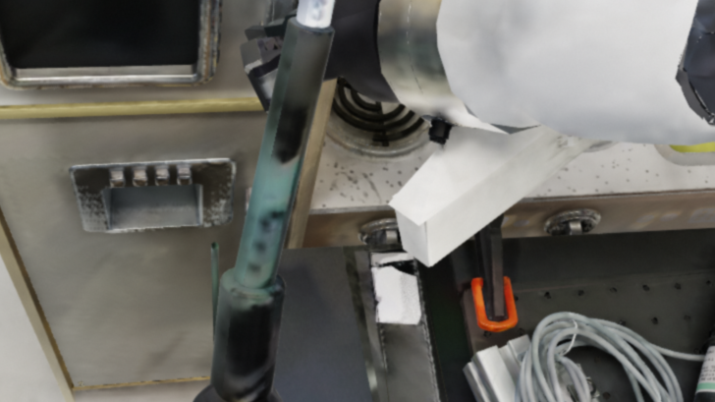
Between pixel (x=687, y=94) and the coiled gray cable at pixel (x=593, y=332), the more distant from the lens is the coiled gray cable at pixel (x=593, y=332).
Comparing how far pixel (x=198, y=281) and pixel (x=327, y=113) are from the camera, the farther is pixel (x=198, y=281).
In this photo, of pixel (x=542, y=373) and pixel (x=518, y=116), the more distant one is pixel (x=542, y=373).
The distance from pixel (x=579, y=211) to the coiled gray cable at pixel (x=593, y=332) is 320 millimetres.
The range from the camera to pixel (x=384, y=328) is 679 millimetres.
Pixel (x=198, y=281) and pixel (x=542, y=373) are 510 millimetres apart.
